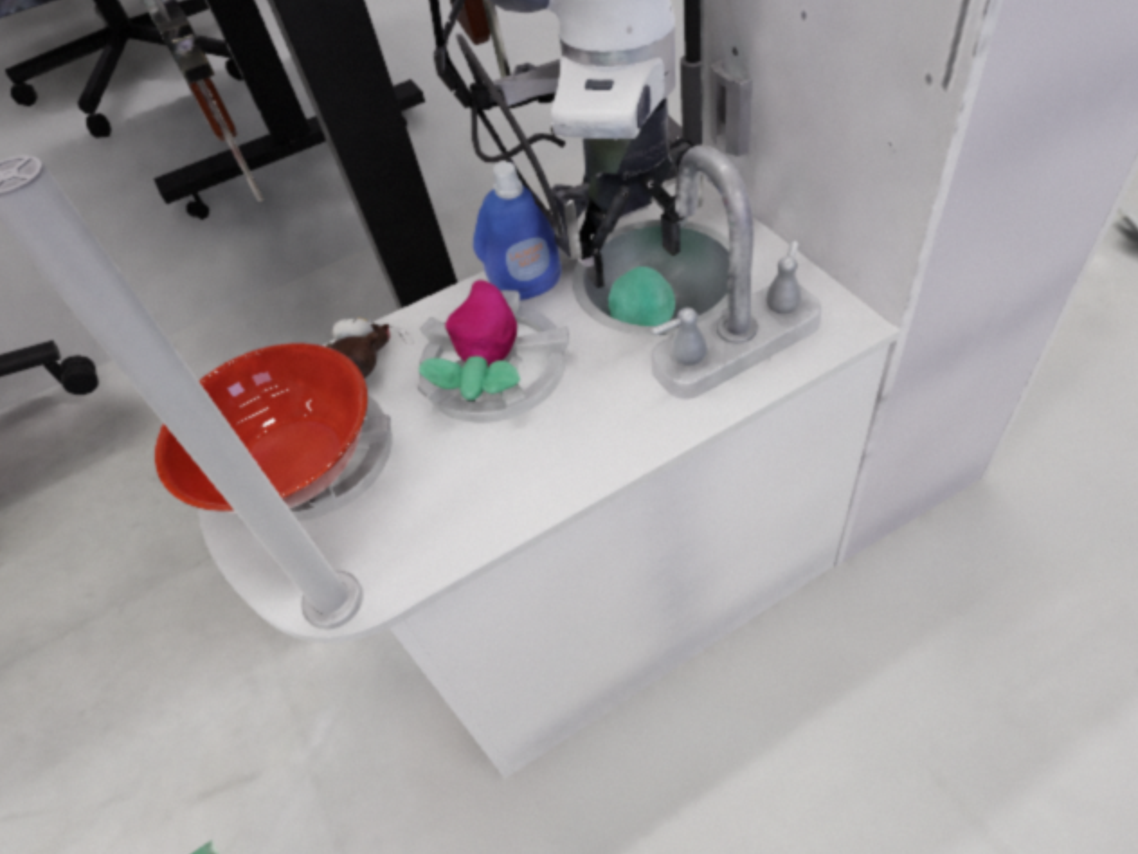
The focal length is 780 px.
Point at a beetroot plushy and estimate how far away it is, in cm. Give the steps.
Position in the image: (479, 334)
Edges: (459, 390), (509, 306)
Apparent size = sqrt((509 - 459)^2 + (390 - 306)^2) = 98 px
Real size: about 8.5 cm
Distance = focal length * real size / apparent size = 780 * 8.5 / 98 = 67.7 cm
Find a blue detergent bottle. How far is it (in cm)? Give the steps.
Position in the image: (523, 229)
Edges: (490, 191), (539, 295)
Apparent size = sqrt((539 - 490)^2 + (295 - 191)^2) = 115 px
Real size: about 10.8 cm
Distance = focal length * real size / apparent size = 780 * 10.8 / 115 = 73.3 cm
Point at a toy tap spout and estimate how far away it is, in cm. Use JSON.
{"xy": [737, 312], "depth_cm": 64.6}
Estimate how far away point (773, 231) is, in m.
0.774
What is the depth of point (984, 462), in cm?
103.0
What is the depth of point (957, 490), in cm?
105.5
